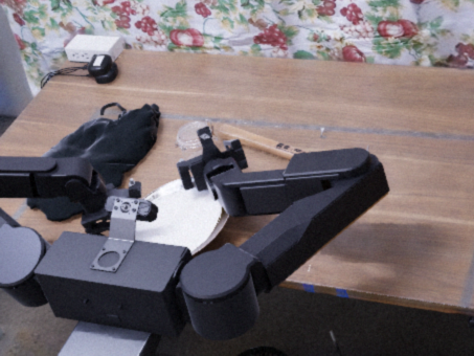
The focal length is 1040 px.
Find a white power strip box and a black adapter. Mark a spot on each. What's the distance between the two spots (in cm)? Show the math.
White power strip box: at (74, 49), depth ≈ 280.0 cm
Black adapter: at (96, 65), depth ≈ 269.1 cm
Difference in the image plane ≈ 9.3 cm
Depth difference = 280.0 − 269.1 = 10.9 cm
Distance = √(difference in the image plane² + depth difference²) = √(9.3² + 10.9²) = 14.3 cm
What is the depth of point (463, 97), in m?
2.386
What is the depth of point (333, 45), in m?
2.590
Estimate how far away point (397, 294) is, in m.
1.956
